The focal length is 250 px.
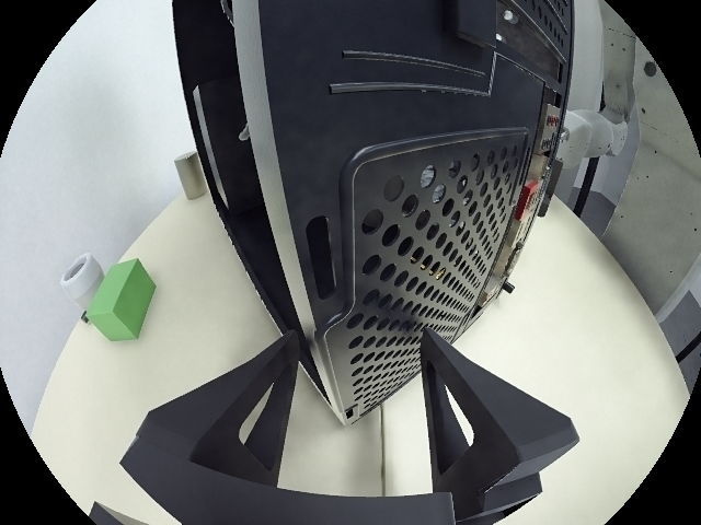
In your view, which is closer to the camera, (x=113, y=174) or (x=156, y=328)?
(x=156, y=328)

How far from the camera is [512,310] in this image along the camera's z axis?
0.670ft

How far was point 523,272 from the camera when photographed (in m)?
0.239

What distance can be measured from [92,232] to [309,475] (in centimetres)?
51.4

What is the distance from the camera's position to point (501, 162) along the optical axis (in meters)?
0.071

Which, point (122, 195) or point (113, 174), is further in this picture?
point (122, 195)

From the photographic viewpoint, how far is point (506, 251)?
0.528 feet

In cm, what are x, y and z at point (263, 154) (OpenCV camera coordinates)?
(-1.4, -1.7, 3.5)

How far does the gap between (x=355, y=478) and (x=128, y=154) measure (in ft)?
2.121

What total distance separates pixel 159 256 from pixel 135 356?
167mm

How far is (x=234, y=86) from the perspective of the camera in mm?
221

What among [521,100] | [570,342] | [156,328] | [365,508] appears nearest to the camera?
[365,508]

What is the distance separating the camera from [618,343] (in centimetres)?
14.9

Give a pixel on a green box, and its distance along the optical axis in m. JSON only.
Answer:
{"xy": [125, 283], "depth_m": 0.185}

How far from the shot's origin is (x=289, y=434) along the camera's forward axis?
13.8cm

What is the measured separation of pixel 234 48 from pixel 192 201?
11.56 inches

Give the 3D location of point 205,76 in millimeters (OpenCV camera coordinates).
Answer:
(-221, -284, 264)

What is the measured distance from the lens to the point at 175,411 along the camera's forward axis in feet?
0.143
